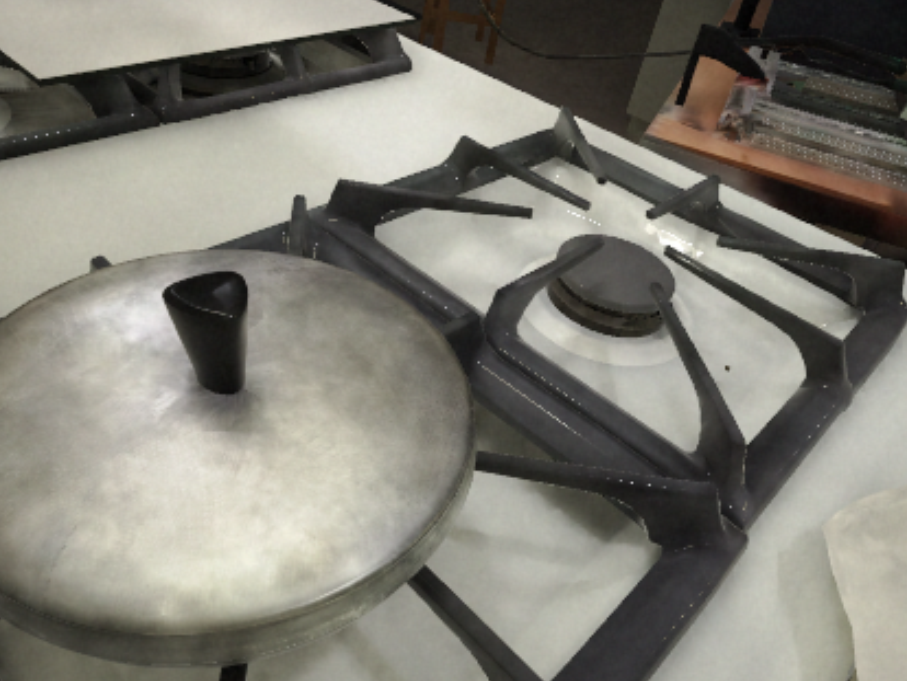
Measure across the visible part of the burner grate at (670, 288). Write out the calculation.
Physical span ≈ 25.2 cm
Edges: (460, 138), (842, 411)
Span in the image = √((842 - 460)² + (411 - 138)²) = 470 px
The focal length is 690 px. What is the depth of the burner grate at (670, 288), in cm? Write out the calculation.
Distance = focal length · physical span / span in the image = 690 · 25.2 / 470 = 37.0 cm
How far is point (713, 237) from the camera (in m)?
0.436
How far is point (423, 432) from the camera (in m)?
0.202
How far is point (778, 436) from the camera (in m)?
0.291
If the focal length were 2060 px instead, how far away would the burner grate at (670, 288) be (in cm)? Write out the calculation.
Distance = focal length · physical span / span in the image = 2060 · 25.2 / 470 = 110.5 cm
